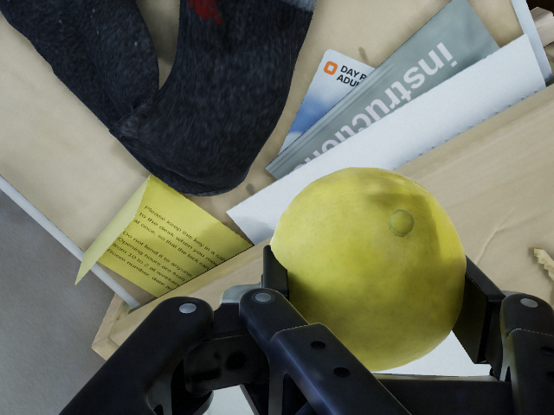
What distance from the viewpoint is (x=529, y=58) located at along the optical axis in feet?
0.92

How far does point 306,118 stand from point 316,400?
0.785 feet

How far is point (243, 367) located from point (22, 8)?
0.24 metres

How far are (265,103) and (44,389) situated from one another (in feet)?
1.13

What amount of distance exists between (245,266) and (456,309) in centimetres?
19.9

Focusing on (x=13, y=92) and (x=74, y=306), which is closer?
(x=13, y=92)

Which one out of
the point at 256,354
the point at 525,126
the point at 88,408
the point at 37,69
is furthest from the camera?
the point at 37,69

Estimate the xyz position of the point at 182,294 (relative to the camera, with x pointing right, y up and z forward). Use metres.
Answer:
(-0.068, -0.063, 0.345)

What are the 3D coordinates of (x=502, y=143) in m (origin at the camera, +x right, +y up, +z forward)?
(0.130, 0.037, 0.276)

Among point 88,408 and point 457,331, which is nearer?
point 88,408

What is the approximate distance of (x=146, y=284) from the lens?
0.38 meters

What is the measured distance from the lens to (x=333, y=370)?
0.284 ft

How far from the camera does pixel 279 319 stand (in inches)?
4.38

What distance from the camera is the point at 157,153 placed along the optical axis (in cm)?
27.4

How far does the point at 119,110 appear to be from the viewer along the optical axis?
0.947 feet

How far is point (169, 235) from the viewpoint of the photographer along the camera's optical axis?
0.35m

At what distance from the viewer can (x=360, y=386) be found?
8.3 centimetres

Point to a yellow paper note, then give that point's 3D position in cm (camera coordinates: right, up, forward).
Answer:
(171, 253), at (-7.9, -3.5, 36.1)

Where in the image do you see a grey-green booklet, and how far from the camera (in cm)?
(421, 66), 28.4 cm
